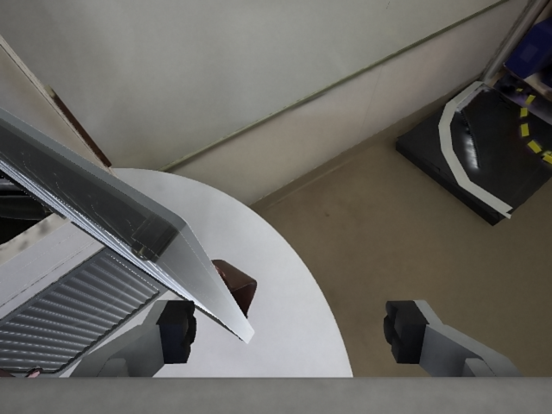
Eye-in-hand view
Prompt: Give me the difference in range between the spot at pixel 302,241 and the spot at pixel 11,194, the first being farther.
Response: Around 1.04 m

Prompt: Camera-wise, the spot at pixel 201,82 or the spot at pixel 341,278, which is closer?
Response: The spot at pixel 201,82

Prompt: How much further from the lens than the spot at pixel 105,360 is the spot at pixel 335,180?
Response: Around 1.42 m

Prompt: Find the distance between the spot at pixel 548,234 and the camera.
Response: Around 1.39 m

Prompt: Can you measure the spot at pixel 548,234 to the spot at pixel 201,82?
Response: Around 1.54 m

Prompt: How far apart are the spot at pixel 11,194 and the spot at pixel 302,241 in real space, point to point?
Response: Around 1.12 m

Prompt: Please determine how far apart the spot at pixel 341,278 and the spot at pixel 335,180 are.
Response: Around 0.46 m

